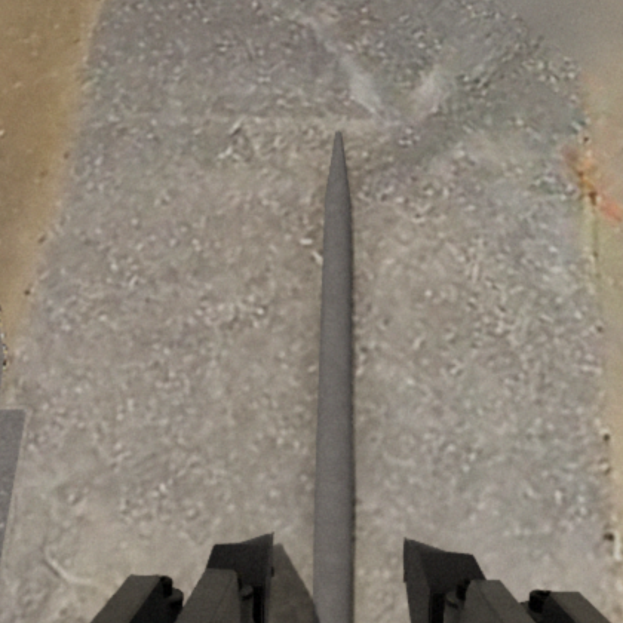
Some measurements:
From where this photo was taken, how far away is the point at [318, 386], in centimetres?
=> 25.2
What's the camera's distance to the long thin grey rod near [335, 334], in centimetres?
=> 25.2
What is the depth value of the point at [447, 337], in centimetres?
=> 25.9
If I drew a straight line from the long thin grey rod near [335, 334] to the point at [54, 524], how long would it be, in centimetres?
=> 9.3
Tell me the distance from the camera to the point at [263, 171]. Measure in centimetres.
=> 28.6
